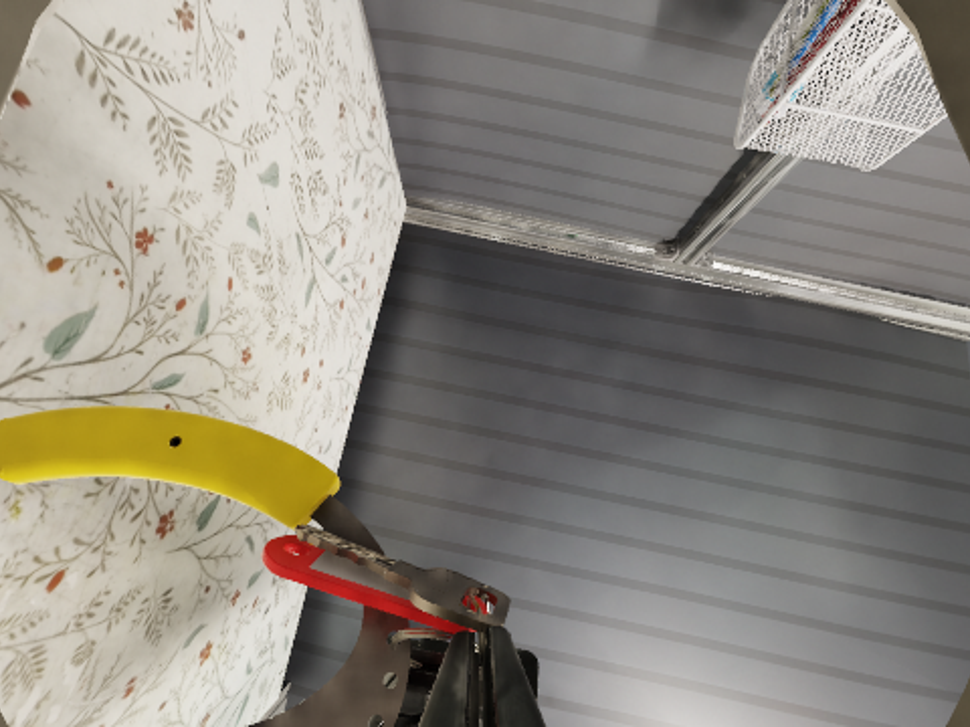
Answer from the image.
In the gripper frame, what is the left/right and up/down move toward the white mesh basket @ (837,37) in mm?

right 215 mm, then up 164 mm

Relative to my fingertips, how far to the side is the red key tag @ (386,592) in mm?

left 19 mm

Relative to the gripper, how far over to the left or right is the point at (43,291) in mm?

left 180 mm

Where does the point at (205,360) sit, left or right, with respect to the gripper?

left

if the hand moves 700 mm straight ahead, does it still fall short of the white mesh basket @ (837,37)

no

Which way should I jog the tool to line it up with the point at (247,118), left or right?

left

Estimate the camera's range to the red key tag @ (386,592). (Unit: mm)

about 102 mm

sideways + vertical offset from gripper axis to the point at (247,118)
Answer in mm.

left 150 mm, then up 121 mm

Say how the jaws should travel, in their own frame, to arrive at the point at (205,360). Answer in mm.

left 182 mm, then down 28 mm, then forward 240 mm

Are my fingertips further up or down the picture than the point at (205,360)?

down

